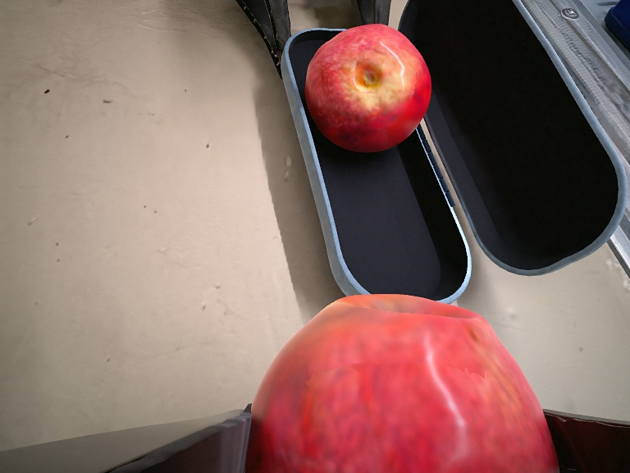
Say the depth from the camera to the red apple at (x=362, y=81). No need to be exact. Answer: 8in.
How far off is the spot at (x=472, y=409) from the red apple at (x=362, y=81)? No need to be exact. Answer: 6in.
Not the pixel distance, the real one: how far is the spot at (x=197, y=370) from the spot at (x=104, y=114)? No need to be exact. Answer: 6in.
